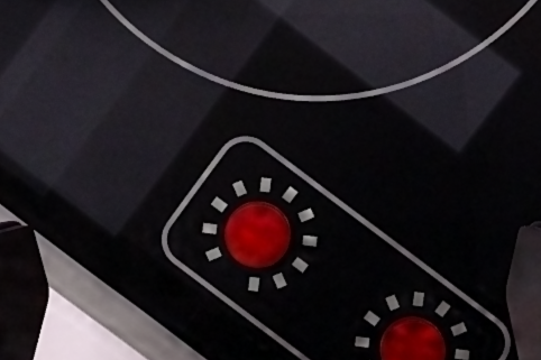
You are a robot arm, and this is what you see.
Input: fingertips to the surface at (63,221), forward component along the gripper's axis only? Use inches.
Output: 2.1 inches from the fingertips.
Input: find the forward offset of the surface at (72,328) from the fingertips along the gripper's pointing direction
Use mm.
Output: About 43 millimetres.
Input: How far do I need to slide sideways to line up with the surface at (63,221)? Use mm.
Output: It comes to 42 millimetres left.
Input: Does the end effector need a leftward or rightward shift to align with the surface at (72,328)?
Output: Going by the photo, left.
